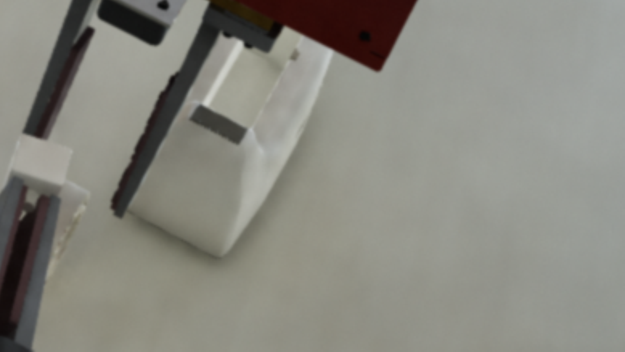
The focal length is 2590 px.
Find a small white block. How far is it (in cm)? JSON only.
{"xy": [26, 159], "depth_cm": 82.5}
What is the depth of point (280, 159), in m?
1.017
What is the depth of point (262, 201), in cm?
102.3
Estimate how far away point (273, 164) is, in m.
1.008
